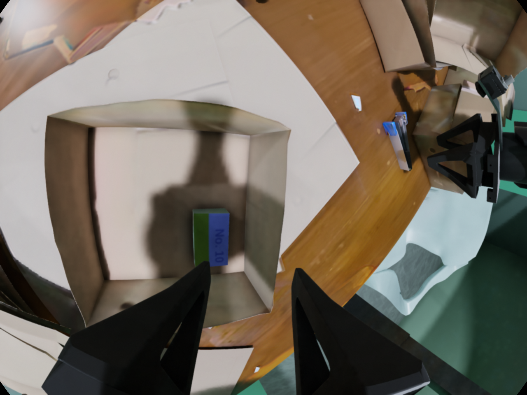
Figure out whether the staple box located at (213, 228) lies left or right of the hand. For the staple box located at (213, 228), it's left.
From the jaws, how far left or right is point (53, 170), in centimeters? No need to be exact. Maybe 12 cm to the left.
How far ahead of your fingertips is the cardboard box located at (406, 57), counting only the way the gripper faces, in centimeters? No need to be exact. About 19 cm, forward only.
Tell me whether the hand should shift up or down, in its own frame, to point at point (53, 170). In the end effector's frame, pointing straight at point (53, 170) requires the gripper to move up.
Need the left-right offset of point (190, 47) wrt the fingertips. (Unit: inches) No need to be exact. 2 in to the left, more or less.
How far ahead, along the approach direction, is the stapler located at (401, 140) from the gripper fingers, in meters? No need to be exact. 0.21 m from the fingertips.
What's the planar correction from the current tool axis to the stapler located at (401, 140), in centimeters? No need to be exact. Go 21 cm to the right and 4 cm up.
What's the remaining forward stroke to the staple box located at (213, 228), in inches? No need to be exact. 3 in ahead.
